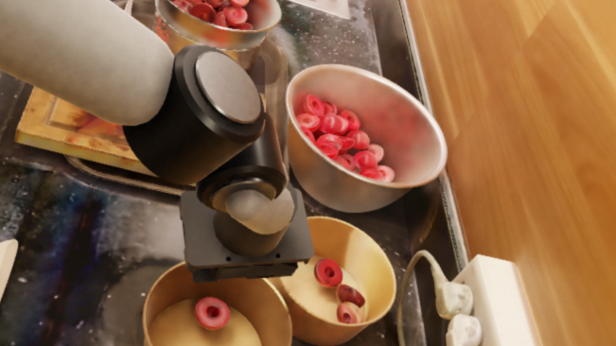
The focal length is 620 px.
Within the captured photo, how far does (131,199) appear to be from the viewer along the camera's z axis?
28.07 inches

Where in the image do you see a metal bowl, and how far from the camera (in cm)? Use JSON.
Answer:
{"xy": [397, 126], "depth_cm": 87.3}

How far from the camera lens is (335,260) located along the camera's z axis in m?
0.750

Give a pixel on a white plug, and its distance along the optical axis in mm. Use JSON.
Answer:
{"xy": [469, 335], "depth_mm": 563}

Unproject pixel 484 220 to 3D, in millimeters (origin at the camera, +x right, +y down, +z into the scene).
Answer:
(199, 54, 703)

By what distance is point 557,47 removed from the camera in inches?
25.54

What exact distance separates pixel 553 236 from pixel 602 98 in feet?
0.439

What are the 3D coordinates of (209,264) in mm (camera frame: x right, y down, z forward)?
(-74, 69, 471)

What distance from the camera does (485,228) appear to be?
27.46 inches

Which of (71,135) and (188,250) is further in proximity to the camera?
(71,135)

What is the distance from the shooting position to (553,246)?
58.3 centimetres

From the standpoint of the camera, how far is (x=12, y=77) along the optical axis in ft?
2.550

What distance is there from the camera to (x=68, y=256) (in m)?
0.636

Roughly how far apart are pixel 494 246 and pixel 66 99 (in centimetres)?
49.8

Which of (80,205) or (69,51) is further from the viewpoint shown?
(80,205)

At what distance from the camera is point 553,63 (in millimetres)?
650

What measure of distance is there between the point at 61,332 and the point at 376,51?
2.483 ft

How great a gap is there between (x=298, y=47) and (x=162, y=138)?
0.750 metres

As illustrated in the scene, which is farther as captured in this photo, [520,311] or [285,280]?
[285,280]
